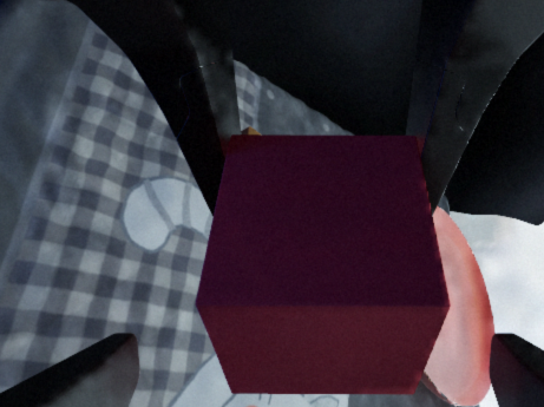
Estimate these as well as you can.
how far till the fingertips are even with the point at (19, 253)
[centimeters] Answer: 11 centimeters
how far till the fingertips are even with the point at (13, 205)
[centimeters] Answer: 12 centimeters
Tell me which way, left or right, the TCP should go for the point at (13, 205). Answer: Left
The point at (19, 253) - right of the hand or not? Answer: No
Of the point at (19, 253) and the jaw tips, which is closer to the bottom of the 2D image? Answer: The jaw tips
